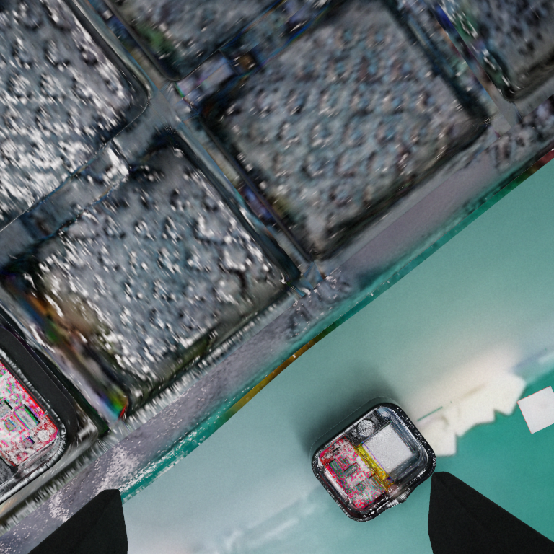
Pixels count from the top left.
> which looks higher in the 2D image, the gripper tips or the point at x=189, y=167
the point at x=189, y=167
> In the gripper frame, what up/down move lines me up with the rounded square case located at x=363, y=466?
down by 81 mm
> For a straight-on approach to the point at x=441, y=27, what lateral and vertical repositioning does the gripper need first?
right by 37 mm and up by 83 mm
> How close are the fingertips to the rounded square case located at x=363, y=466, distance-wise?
roughly 142 mm
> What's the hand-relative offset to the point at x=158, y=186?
left by 25 mm, up by 50 mm and forward by 46 mm
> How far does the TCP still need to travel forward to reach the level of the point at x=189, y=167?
roughly 47 mm
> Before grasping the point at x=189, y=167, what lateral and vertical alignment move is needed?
left by 18 mm and up by 54 mm
